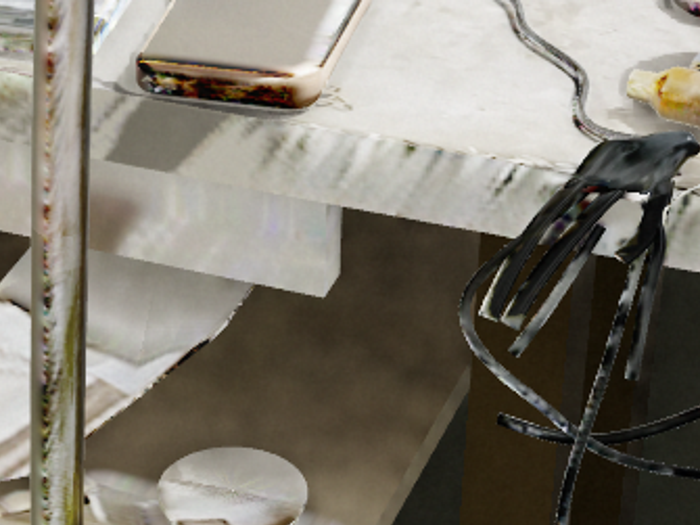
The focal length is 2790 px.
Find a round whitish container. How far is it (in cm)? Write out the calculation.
Location: (228, 480)
Opposite edges: (158, 501), (307, 501)
Apparent size = 307 − 158 = 149 px
True size ≈ 6.1 cm
Distance = focal length × true size / apparent size = 2790 × 6.1 / 149 = 114.2 cm
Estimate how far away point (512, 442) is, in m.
1.26
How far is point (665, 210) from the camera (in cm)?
95.7
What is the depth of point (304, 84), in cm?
101.8
